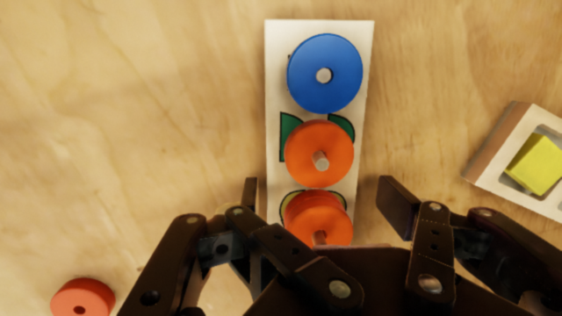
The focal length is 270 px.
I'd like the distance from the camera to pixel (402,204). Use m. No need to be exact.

0.14 meters

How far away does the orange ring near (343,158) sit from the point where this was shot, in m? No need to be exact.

0.14 meters

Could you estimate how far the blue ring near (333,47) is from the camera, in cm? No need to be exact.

12 centimeters

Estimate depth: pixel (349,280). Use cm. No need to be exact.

7 centimeters

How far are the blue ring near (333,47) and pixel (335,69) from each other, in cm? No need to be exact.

1 centimeter

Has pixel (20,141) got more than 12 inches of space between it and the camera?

No

